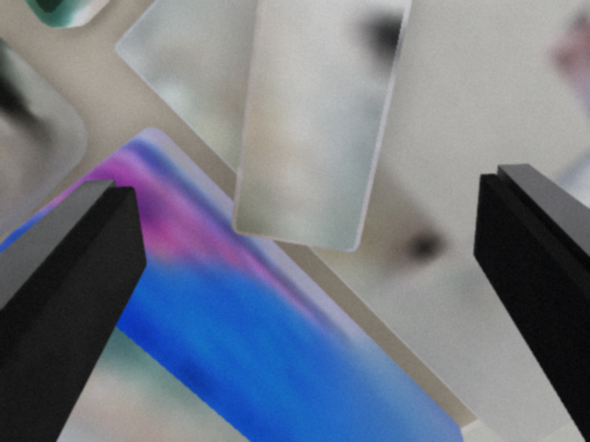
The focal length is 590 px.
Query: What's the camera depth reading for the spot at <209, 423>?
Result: About 112 mm
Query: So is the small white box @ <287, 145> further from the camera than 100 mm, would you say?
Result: Yes
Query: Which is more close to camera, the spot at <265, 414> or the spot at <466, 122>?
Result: The spot at <265, 414>
